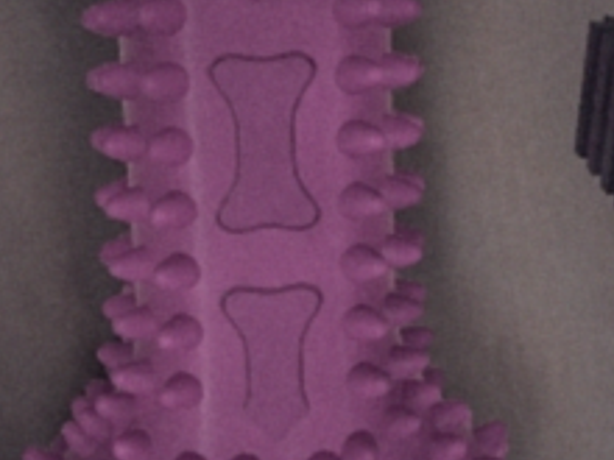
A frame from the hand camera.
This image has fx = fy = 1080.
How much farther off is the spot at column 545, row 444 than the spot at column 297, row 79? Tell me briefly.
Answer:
About 3.9 cm.
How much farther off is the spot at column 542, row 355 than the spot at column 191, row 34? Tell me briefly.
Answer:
About 3.8 cm.
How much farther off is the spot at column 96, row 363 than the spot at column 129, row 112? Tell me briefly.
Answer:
About 2.5 cm.
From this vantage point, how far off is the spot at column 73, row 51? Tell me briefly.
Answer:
Roughly 12.7 cm from the viewpoint.
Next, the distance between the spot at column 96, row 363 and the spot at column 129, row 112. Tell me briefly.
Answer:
Best guess: 3.9 cm.
